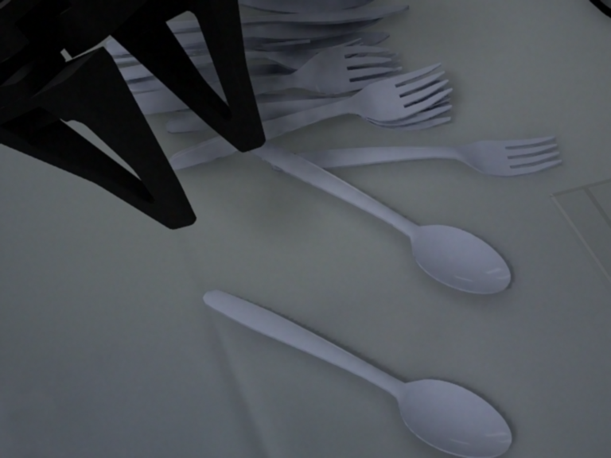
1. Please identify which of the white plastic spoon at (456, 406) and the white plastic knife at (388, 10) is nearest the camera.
The white plastic spoon.
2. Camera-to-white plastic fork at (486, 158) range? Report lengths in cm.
57.6 cm.
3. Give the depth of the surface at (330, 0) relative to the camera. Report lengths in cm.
64.2 cm.
